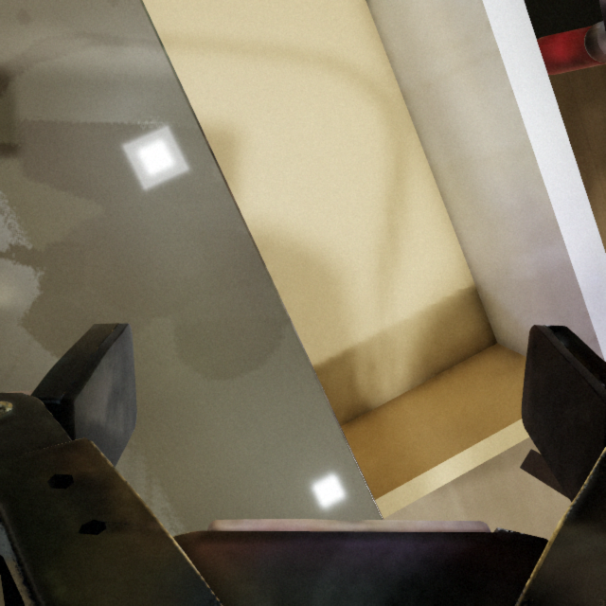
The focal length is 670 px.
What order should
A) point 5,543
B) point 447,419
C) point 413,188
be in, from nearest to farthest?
1. point 5,543
2. point 447,419
3. point 413,188

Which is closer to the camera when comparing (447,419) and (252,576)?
(252,576)

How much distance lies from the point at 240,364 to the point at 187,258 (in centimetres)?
4.3

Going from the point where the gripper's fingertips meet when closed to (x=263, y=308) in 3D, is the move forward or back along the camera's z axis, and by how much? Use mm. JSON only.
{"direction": "forward", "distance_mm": 94}

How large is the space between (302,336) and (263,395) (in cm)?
17.9

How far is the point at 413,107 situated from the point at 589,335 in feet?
0.56

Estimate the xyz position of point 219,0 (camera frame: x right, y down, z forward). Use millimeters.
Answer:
(-47, -171, 377)

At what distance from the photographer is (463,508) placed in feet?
4.44

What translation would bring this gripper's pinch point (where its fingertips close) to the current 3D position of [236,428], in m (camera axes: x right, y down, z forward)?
(-0.029, 0.036, 0.100)

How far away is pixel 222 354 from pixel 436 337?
238mm

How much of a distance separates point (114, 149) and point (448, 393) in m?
0.28

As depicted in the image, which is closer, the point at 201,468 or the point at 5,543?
the point at 5,543

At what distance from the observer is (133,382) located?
13.4cm

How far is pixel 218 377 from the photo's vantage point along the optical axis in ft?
0.79

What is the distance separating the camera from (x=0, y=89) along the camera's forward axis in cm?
20.7

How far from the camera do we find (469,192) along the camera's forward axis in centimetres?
38.7

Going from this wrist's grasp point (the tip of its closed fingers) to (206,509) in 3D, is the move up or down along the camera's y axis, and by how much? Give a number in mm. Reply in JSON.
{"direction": "down", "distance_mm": 67}

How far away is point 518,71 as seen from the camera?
0.30 metres

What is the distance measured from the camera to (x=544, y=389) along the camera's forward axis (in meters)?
0.12

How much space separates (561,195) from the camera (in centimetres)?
31.1

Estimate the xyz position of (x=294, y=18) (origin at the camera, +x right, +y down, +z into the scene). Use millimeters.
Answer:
(-5, -166, 388)

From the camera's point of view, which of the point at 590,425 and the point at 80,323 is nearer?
the point at 590,425

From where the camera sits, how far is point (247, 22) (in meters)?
0.38

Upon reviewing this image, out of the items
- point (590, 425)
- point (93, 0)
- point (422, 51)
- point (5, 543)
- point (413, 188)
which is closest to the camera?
point (5, 543)

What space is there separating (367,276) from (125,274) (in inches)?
8.84

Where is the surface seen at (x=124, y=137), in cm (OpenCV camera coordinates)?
(-5.8, -5.4, 21.8)

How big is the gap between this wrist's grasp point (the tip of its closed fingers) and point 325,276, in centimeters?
27.6
